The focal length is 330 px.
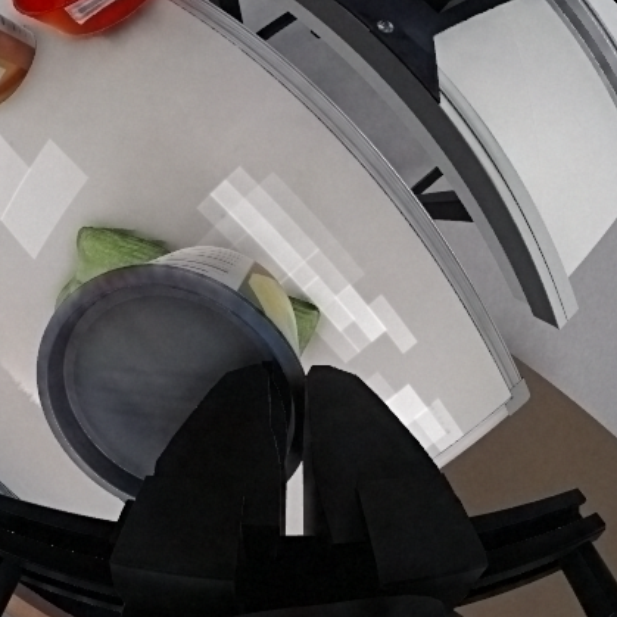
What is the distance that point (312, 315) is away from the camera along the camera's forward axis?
0.177 m

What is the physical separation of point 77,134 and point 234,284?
178 mm

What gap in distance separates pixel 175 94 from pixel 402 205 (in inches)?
5.56

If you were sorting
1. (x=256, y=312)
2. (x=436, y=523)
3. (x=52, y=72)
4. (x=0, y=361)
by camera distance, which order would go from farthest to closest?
(x=0, y=361) → (x=52, y=72) → (x=256, y=312) → (x=436, y=523)

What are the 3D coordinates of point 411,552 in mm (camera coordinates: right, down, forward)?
(10, 23, 25)

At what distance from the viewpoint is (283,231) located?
17.9cm

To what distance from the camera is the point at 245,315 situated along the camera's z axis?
2.38 inches

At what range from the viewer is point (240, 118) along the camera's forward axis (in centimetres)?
16.0

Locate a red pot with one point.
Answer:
(90,25)

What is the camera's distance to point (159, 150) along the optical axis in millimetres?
160

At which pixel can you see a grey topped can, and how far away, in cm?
(8, 90), 12.5 cm

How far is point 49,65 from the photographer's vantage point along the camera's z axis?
0.433 ft

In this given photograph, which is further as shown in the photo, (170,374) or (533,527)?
(170,374)

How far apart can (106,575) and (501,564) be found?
0.050m

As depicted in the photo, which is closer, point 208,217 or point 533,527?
point 533,527

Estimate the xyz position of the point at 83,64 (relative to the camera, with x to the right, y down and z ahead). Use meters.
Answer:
(-0.132, -0.160, 0.137)

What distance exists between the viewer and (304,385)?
65mm

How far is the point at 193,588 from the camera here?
0.021 m

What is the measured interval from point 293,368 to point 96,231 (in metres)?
0.151
